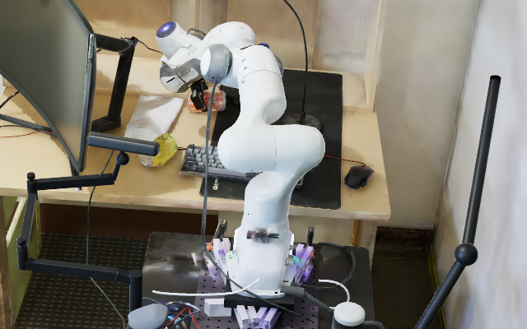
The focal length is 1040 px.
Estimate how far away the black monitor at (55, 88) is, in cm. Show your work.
Physical span ≈ 33.2 cm
Edge pixels: (14, 88), (126, 88)
Span in the image = 126 - 14 = 112 px
Depth = focal length * physical span / span in the image = 1040 * 33.2 / 112 = 308.3 cm
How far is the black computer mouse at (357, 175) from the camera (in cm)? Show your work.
Physical span ≈ 6.1 cm
Edge pixels: (349, 171), (367, 181)
Span in the image = sqrt((367 - 349)^2 + (181 - 171)^2) = 21 px
Depth = focal length * physical span / span in the image = 1040 * 6.1 / 21 = 302.1 cm
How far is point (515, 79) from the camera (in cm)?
299.8
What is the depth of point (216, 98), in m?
3.314
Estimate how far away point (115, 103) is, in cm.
319.0
